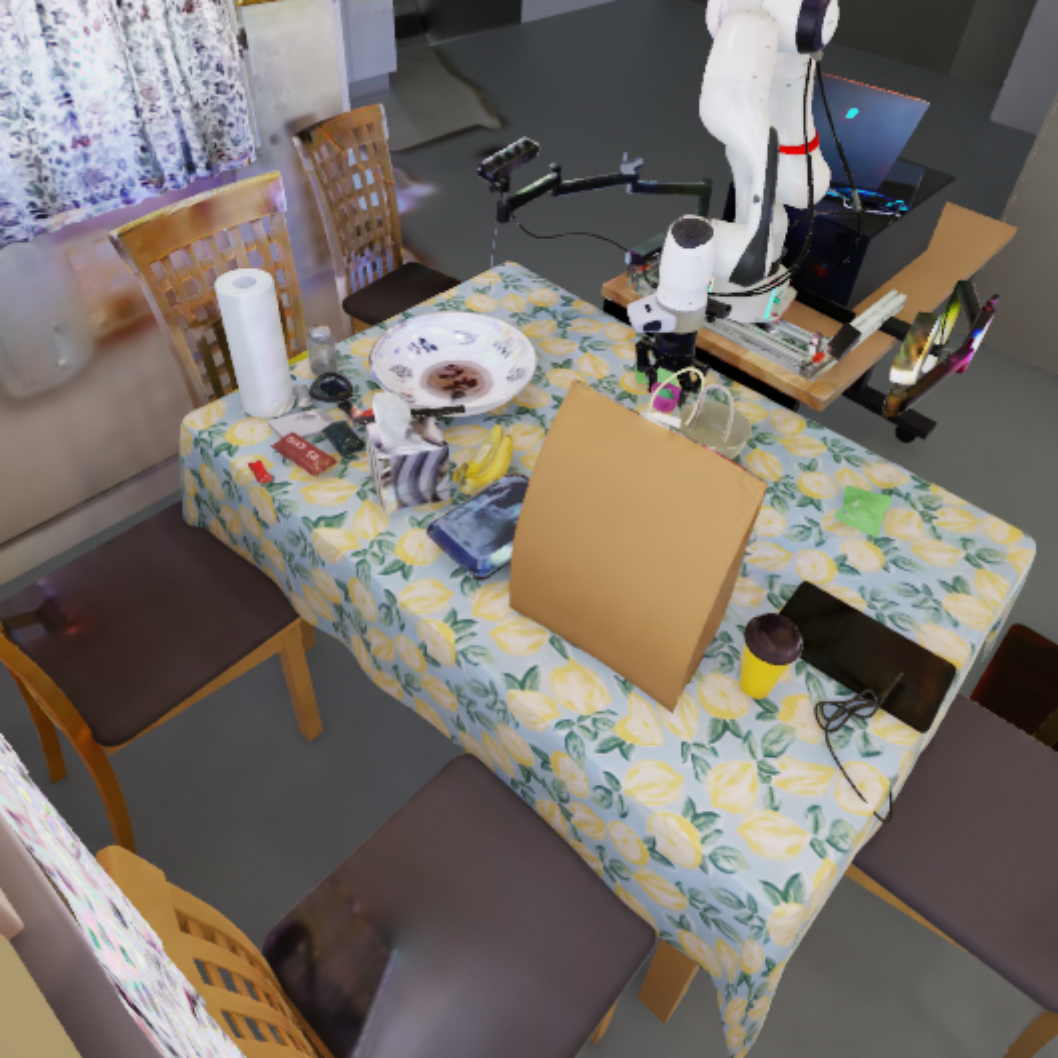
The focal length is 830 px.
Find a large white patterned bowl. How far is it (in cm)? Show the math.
Position in the image: (403, 365)
Endpoints: (369, 363), (537, 363)
Size in pixels = 537 - 369 = 168 px
True size ~ 33.8 cm
Distance = focal length * true size / size in pixels = 830 * 33.8 / 168 = 167.0 cm
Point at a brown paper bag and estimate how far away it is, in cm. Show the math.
Position in the image: (608, 477)
Endpoints: (527, 488), (740, 559)
Size in pixels = sqrt((740 - 527)**2 + (559 - 488)**2) = 225 px
True size ~ 31.8 cm
Distance = focal length * true size / size in pixels = 830 * 31.8 / 225 = 117.3 cm
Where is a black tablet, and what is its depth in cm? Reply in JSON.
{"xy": [864, 644], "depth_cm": 132.7}
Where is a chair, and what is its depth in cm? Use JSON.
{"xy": [978, 820], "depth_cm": 140.9}
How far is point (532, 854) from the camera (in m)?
1.297
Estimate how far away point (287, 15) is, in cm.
206.1
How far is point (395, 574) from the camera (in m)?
1.372
